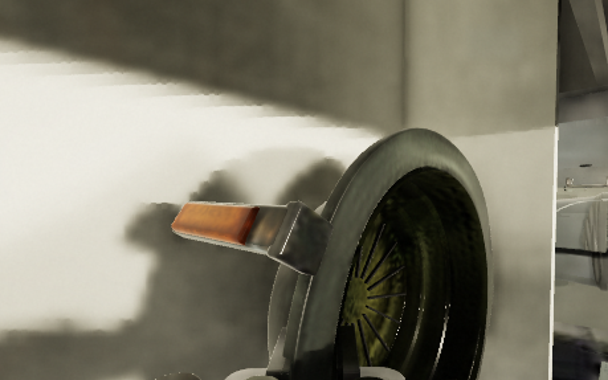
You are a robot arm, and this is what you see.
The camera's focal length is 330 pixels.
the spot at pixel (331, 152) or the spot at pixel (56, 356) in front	spot at pixel (56, 356)
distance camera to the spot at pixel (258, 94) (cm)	18.9
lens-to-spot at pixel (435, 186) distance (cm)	18.6
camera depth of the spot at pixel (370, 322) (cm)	20.3
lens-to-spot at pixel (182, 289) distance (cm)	15.7
